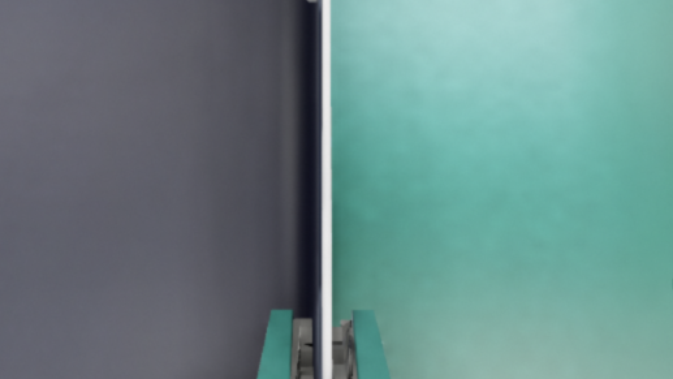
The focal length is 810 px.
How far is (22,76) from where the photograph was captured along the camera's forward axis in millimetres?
190

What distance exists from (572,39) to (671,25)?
2.9 cm

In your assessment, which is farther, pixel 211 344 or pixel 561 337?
pixel 561 337

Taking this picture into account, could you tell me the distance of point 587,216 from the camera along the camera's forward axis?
0.217 m

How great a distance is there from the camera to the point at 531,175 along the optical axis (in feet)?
0.723

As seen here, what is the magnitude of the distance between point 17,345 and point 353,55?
118 mm

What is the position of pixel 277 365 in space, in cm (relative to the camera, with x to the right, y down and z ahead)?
(-0.9, 2.8, 13.0)

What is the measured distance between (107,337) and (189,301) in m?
0.019

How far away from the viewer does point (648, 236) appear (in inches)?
8.51

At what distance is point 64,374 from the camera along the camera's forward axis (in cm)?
17.0

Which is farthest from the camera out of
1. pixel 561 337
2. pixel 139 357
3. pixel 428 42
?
pixel 428 42

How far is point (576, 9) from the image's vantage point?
0.771ft

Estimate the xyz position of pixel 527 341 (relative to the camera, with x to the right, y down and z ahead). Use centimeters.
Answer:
(4.9, 3.9, 20.7)

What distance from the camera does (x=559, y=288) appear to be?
0.694 ft

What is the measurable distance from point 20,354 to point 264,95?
0.079m

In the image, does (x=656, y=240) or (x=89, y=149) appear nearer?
(x=89, y=149)

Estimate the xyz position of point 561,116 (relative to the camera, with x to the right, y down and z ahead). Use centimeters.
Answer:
(6.2, -2.0, 22.5)

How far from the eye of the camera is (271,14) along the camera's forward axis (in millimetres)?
195

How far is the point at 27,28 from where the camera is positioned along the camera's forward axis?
193 millimetres

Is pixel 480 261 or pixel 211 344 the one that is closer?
pixel 211 344

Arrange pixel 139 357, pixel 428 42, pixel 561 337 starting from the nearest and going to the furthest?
pixel 139 357
pixel 561 337
pixel 428 42

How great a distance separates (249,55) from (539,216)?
0.088 meters

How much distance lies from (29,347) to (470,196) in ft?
0.382
